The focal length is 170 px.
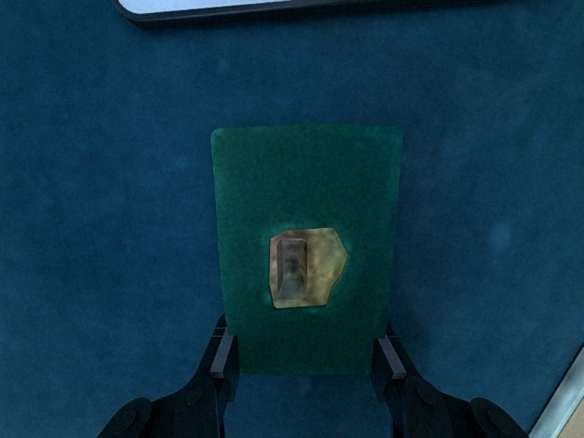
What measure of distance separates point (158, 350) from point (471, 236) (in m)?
0.225

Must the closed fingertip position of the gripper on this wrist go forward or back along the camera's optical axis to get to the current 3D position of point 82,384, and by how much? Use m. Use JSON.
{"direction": "forward", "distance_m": 0.025}

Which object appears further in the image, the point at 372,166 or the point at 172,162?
the point at 172,162

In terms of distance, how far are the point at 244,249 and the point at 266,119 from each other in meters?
0.074

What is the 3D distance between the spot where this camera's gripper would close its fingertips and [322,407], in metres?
0.093

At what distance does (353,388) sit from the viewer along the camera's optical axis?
127mm

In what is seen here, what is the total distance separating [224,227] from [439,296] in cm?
14.1

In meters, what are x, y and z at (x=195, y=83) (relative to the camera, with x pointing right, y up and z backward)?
(-0.052, 0.074, -0.093)

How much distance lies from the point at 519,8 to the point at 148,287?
262 mm

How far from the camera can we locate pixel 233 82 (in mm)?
93

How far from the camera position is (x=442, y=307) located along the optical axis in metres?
0.115

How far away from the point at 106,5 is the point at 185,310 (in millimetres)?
176

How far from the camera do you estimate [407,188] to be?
10.2cm

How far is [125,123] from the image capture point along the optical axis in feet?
0.318

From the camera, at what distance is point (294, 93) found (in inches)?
3.70

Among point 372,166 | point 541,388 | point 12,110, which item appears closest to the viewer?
point 372,166

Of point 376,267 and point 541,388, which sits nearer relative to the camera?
point 376,267

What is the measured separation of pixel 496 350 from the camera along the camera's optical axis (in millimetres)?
121

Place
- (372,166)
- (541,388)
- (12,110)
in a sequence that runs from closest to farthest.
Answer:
(372,166) < (12,110) < (541,388)

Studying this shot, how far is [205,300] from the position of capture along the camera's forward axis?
115 mm

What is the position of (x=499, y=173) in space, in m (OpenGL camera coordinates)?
(0.122, 0.027, -0.100)

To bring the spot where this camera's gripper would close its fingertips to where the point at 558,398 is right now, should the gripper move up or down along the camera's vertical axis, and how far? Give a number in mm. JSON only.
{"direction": "down", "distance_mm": 73}

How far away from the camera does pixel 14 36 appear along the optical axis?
3.55 inches

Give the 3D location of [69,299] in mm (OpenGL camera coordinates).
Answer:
(-151, -54, -116)

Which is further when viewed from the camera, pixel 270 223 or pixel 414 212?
pixel 414 212

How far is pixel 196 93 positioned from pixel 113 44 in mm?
48

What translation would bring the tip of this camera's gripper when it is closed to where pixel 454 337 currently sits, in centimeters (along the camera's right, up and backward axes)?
(10.7, -2.6, -1.6)
